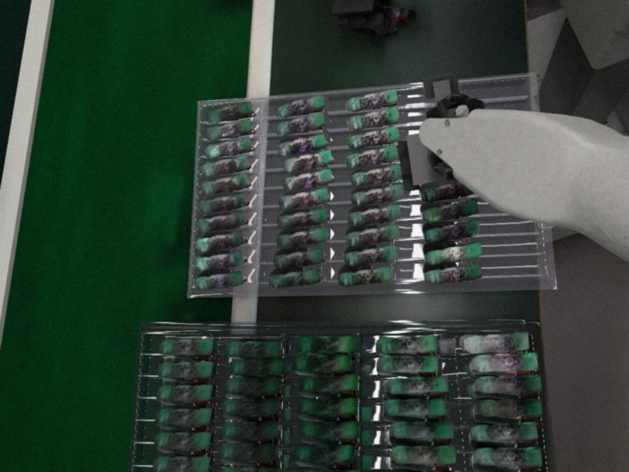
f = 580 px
Q1. what is distance of the green circuit board at <316, 216> to the camera
No need to be exact.
A1. about 84 centimetres

Q2. is pixel <163, 311> closer than 200 centimetres to the camera
(Y/N)
A2. Y

Q3. How far away from the viewer does pixel <461, 29> sit? No need to be exact.
A3. about 92 centimetres

Q4. What's the depth of pixel <17, 429> in this frame? No need to be exact.
A4. about 91 centimetres

Q5. Which lies at the greater depth: pixel <605, 402> or pixel <180, 15>?
A5. pixel <605, 402>

Q6. need distance pixel <163, 311> to the green circuit board at <316, 216>
No need to be exact.
A6. about 29 centimetres

Q7. does pixel <548, 101> sit further than 300 centimetres away from the lens
(Y/N)
A7. N

